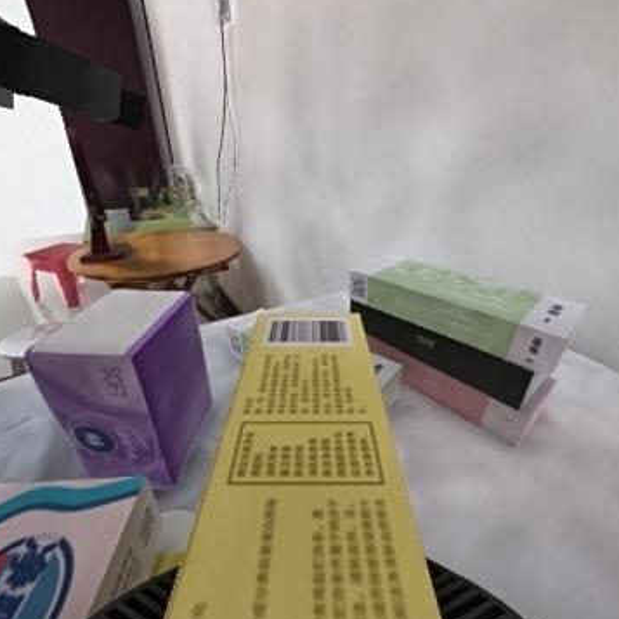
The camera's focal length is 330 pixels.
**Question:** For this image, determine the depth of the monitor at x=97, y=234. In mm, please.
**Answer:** 1183 mm

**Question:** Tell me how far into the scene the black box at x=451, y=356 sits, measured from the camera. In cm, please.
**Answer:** 28.3 cm

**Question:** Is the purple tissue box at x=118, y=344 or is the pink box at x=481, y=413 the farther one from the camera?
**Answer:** The pink box

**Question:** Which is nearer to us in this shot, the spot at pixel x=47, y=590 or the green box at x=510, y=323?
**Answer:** The spot at pixel x=47, y=590

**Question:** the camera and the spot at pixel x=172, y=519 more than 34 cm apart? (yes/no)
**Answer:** No

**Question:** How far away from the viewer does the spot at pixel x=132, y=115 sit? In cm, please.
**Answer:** 28.9 cm

